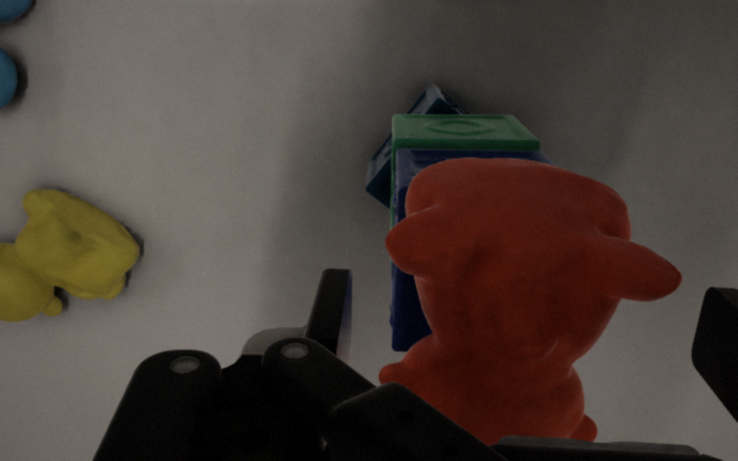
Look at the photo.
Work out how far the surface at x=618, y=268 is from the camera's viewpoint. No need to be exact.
14 centimeters
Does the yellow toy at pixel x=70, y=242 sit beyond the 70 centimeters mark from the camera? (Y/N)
N
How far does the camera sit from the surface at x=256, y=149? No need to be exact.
35 centimeters
